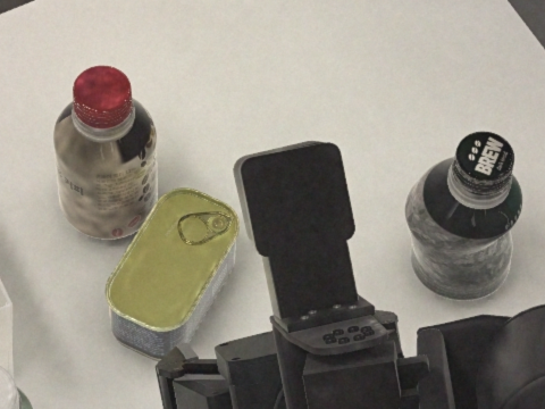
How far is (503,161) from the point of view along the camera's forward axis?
1.16 metres

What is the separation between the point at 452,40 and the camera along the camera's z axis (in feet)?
4.51

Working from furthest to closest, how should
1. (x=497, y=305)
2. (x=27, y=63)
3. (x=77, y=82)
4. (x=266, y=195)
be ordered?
(x=27, y=63) > (x=497, y=305) > (x=77, y=82) > (x=266, y=195)

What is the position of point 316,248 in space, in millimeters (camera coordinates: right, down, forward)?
(20, 20, 875)

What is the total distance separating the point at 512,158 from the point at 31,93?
0.36 metres

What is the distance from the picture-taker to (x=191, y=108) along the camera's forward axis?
1.33 m

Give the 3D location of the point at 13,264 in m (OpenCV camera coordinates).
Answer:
(-0.169, 0.039, 1.264)

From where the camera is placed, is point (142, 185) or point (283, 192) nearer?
point (283, 192)

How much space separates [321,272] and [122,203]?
37.6 centimetres

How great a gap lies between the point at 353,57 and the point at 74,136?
251mm

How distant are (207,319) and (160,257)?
0.194 feet

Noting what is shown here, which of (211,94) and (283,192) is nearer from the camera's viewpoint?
(283,192)

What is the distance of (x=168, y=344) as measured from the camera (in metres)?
1.21

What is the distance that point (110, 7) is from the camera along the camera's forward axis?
1.38m

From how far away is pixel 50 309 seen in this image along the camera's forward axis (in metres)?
1.25

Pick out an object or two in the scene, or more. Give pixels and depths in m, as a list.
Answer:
- black-capped bottle (477, 265): 1.219 m
- rectangular can (141, 294): 1.201 m
- red-capped bottle (118, 200): 1.227 m

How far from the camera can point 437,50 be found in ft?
4.49

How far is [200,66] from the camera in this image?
135.3 centimetres
